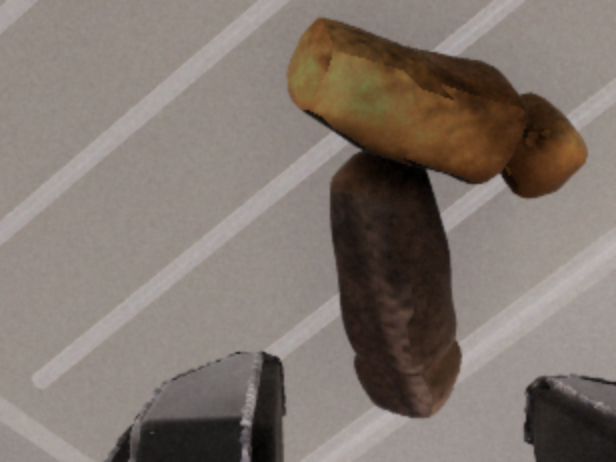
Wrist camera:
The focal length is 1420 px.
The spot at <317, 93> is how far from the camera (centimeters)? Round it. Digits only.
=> 11
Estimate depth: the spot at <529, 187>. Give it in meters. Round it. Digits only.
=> 0.11
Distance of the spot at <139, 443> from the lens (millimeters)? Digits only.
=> 76
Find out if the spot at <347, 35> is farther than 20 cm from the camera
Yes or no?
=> No
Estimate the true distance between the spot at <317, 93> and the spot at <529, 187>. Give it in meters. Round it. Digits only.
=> 0.02
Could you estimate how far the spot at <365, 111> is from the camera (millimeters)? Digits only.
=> 106
